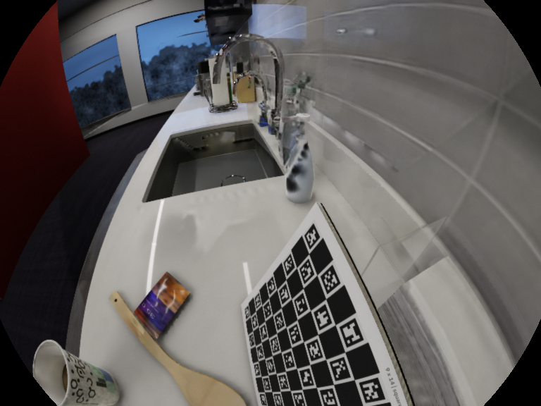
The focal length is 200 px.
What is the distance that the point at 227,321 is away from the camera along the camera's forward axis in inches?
10.05

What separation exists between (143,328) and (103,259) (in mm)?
211

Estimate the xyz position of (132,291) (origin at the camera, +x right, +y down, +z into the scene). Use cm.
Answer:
(-24.7, 15.8, 28.1)

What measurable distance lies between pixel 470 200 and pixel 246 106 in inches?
47.58

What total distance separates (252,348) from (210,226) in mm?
255

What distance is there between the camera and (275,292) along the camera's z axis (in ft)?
0.634

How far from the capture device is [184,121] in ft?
3.293

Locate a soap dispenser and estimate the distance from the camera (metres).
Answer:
[302, 171], 0.394 metres

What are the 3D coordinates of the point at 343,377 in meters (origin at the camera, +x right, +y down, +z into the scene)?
(0.046, 0.111, 0.089)

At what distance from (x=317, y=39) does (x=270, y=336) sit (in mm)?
622

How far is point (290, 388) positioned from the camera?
4.98 inches

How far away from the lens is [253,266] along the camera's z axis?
329mm

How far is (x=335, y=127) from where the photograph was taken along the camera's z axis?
45.8cm

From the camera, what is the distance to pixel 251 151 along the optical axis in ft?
3.356

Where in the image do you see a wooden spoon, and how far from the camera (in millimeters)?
(199,388), 171 millimeters

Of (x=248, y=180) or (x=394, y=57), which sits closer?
(x=394, y=57)

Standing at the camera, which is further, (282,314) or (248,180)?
(248,180)

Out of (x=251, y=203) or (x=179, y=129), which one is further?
(x=179, y=129)

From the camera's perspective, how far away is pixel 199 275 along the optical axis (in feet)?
1.035
